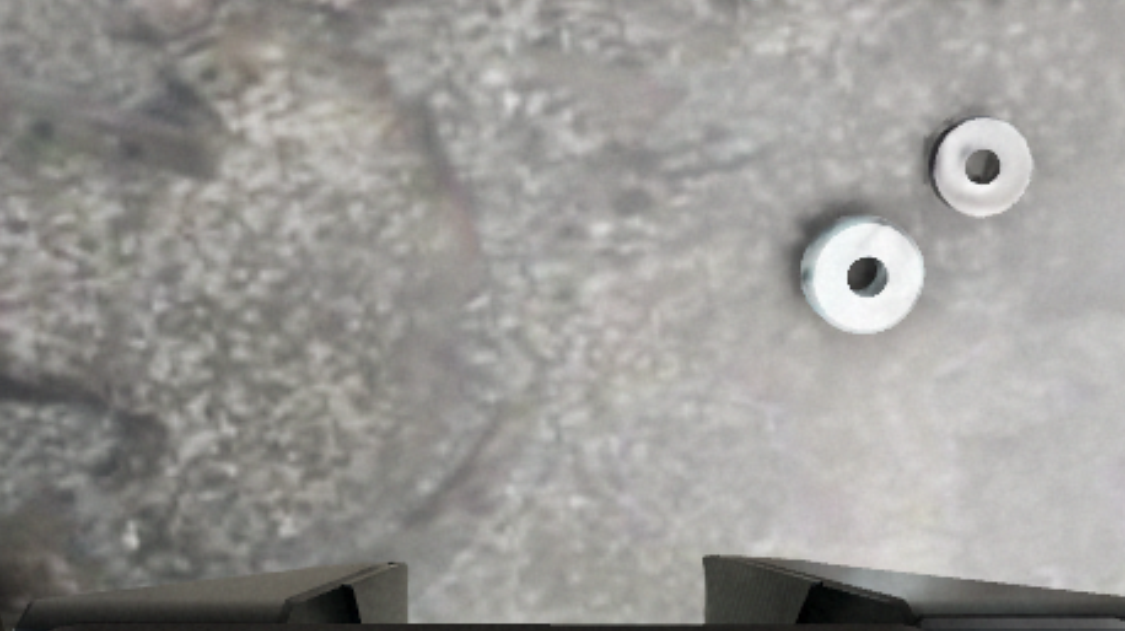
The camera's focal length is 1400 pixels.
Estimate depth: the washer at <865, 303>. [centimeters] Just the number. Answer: 25.9
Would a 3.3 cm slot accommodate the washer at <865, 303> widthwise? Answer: Yes
